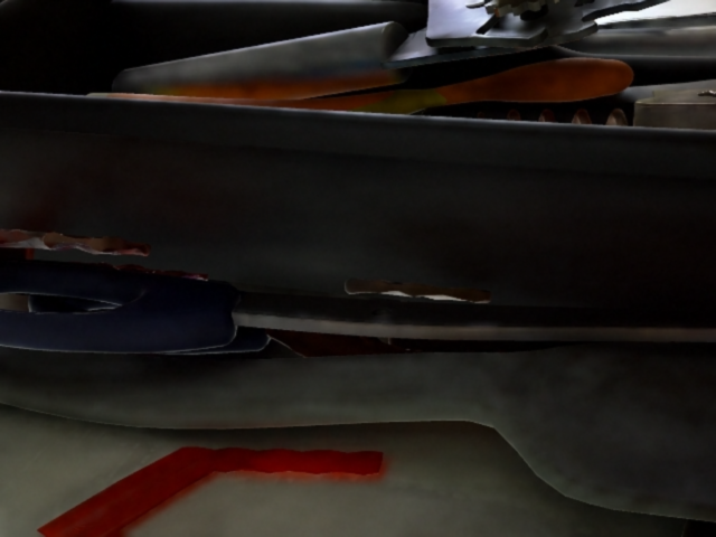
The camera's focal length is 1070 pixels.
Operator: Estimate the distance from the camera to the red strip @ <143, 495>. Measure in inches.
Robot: 8.3in
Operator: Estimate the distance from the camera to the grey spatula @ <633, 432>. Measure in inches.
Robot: 7.0in
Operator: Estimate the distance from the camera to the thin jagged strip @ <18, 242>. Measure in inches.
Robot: 9.8in
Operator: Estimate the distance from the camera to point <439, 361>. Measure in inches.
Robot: 8.1in
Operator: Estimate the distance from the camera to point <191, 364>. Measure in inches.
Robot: 9.3in
